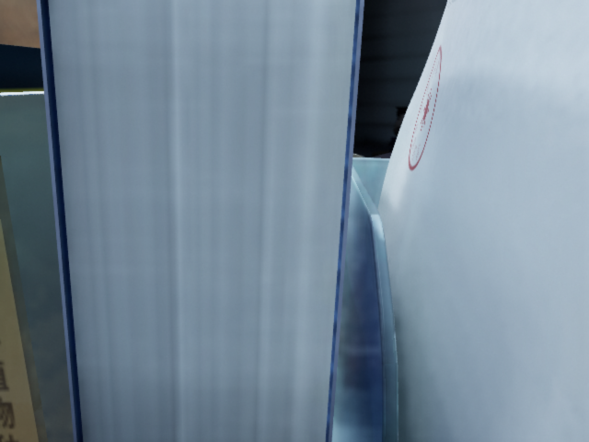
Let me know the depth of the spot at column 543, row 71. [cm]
about 8.9 cm
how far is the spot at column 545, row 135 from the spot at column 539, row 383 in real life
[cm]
about 4.0 cm
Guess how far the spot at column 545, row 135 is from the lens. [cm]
about 8.6 cm
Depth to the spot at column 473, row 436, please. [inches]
about 3.8 in
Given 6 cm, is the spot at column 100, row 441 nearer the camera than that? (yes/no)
yes
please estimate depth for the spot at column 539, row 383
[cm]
about 7.9 cm
